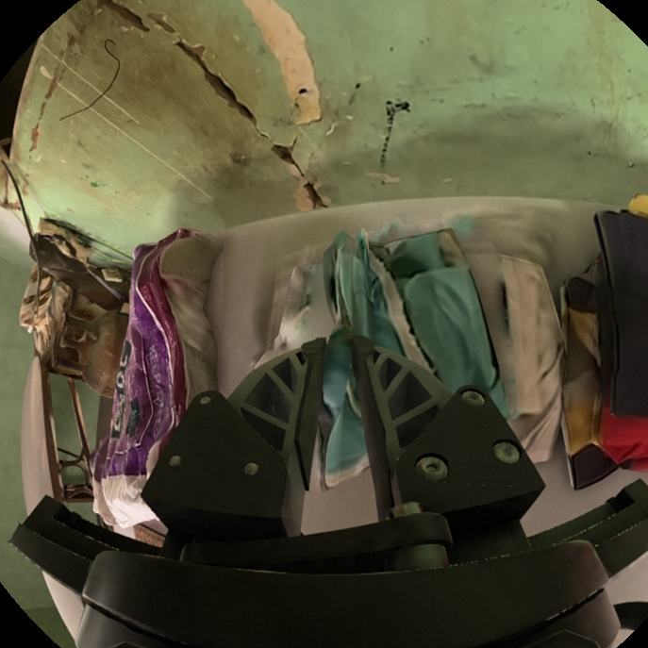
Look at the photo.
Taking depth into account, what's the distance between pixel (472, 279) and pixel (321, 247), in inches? 6.1 inches
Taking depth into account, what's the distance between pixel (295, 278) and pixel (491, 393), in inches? 7.1 inches
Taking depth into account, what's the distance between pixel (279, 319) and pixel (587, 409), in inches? 10.7 inches
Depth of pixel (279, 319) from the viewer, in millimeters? 281 millimeters
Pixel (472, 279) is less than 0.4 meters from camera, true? Yes
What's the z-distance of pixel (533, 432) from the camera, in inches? 5.3 inches
